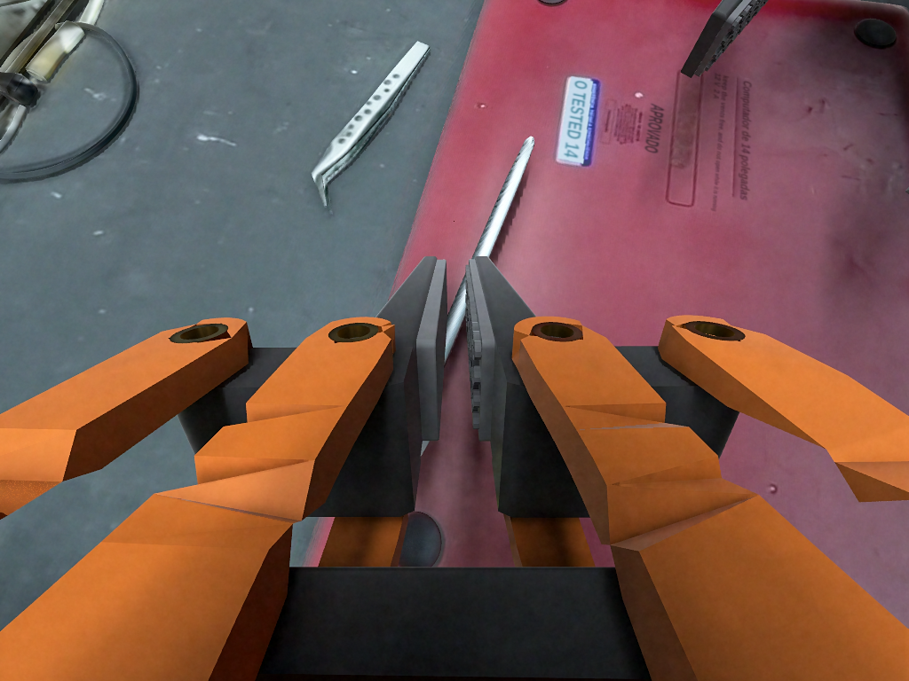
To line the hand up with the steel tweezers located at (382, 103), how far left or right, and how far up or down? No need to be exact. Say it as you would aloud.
Two inches to the left, three inches up
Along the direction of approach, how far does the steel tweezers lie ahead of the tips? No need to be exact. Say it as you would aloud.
Four inches
